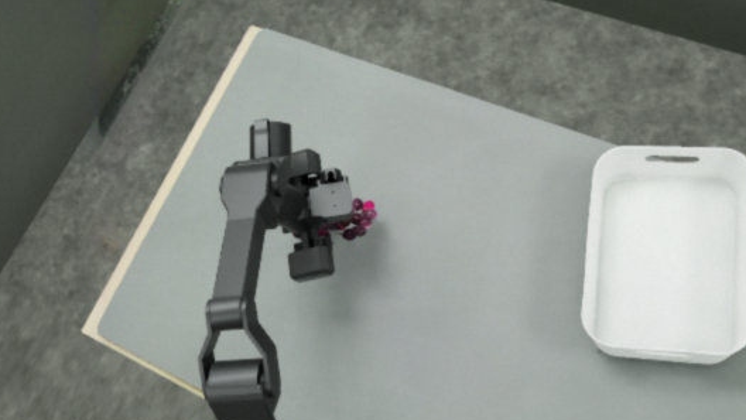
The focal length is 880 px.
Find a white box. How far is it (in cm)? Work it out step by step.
Location: (674, 239)
Endpoints: (665, 360), (676, 147)
Span in pixels = sqrt((676 - 665)^2 + (360 - 147)^2) = 213 px
Real span ≈ 29.4 cm
Distance from the camera = focal length * real span / span in pixels = 880 * 29.4 / 213 = 121.5 cm
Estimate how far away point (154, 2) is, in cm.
263.1
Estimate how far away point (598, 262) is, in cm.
127.2
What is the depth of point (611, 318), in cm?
124.1
